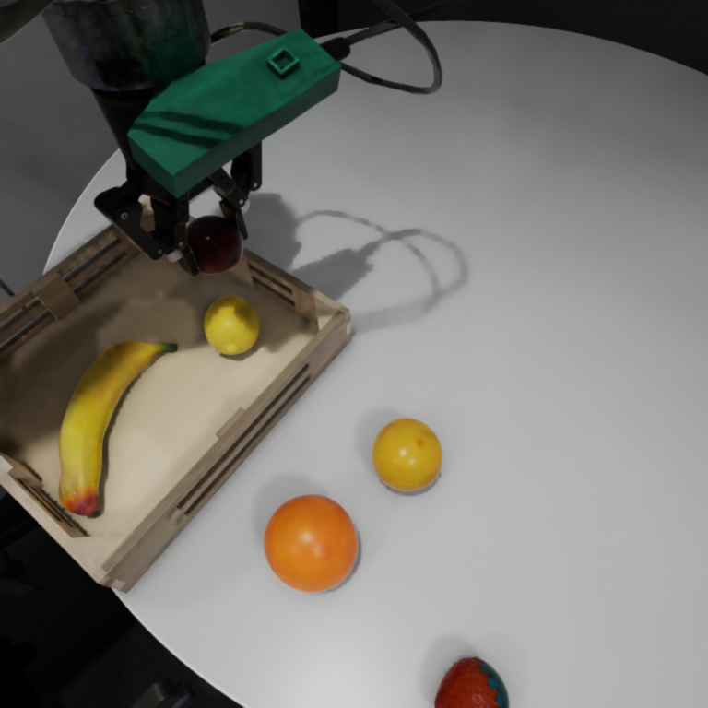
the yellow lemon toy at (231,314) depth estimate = 495 millimetres
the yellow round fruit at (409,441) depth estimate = 421 millimetres
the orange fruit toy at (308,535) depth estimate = 374 millimetres
